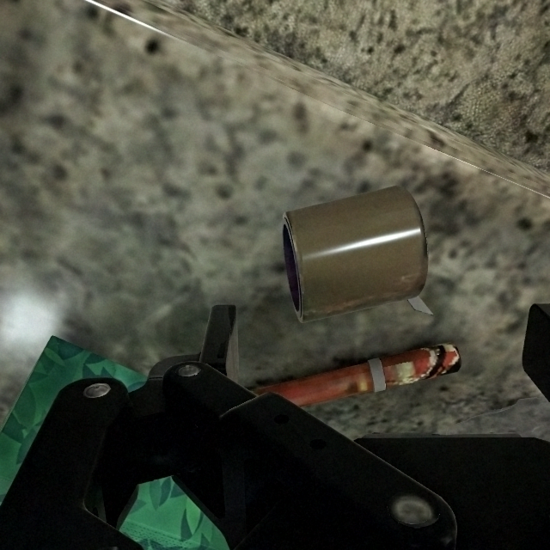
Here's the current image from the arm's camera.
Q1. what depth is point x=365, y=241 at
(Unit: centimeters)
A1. 21.2 cm

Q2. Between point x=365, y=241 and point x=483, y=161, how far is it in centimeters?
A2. 9.2 cm

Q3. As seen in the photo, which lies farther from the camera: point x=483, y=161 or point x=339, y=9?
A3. point x=339, y=9

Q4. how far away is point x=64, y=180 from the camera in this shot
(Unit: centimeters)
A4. 25.8 cm

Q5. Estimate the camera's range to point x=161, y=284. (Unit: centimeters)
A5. 29.3 cm

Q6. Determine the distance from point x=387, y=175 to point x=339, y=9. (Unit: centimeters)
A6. 13.0 cm

